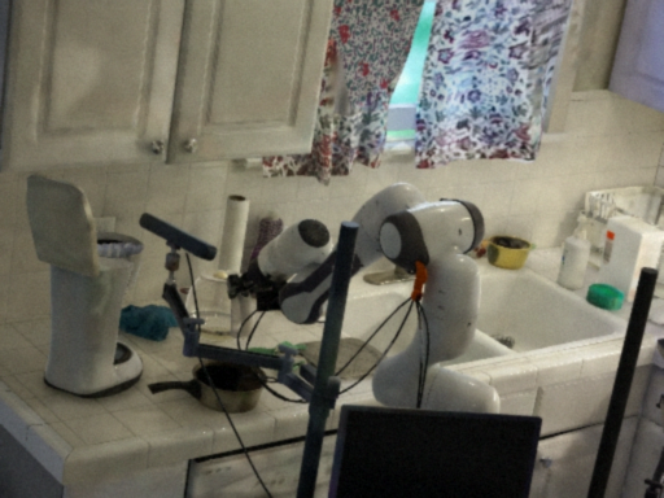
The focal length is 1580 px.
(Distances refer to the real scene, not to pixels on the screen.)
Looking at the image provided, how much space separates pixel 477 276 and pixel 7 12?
1.026m

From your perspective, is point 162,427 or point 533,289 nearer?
point 162,427

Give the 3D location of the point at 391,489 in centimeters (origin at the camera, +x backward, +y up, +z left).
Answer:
(-275.4, -42.0, -10.3)

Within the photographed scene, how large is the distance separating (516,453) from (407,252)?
16.60 inches

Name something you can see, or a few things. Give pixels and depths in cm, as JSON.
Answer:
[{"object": "white coffee maker", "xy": [81, 278], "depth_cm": 320.4}, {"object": "tall hollow tube", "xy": [231, 218], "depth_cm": 379.0}, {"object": "white soap bottle", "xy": [572, 252], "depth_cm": 433.7}]

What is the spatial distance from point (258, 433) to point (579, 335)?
1.267 m

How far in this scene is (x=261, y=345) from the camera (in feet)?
12.140

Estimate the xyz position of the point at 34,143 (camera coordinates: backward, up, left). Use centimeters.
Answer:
(-311.9, 20.9, 58.9)

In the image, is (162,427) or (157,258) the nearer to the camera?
(162,427)

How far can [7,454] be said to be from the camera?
10.782 feet

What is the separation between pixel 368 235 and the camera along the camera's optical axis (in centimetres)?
308.9

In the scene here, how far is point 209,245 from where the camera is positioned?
2.921 m

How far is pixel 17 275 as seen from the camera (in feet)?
11.745

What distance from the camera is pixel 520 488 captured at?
2.819 meters

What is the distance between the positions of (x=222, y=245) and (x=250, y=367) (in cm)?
60.3

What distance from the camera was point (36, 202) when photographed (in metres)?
3.089

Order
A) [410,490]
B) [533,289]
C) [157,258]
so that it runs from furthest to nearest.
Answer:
[533,289] → [157,258] → [410,490]

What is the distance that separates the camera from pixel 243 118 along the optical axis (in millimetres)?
3403
